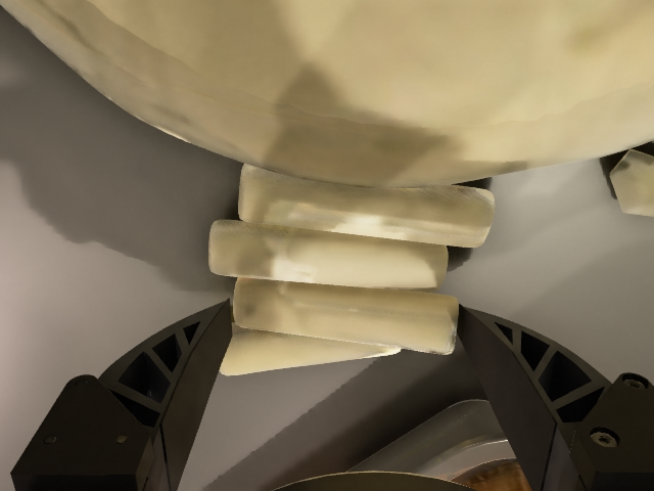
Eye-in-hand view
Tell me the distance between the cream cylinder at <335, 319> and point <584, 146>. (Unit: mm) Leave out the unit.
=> 95
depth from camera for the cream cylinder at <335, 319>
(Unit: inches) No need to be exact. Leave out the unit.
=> 8
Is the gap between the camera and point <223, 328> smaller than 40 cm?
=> yes
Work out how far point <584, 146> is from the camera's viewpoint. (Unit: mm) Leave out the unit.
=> 161
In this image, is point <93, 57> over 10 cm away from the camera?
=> yes
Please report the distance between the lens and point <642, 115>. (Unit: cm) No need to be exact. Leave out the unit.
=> 15
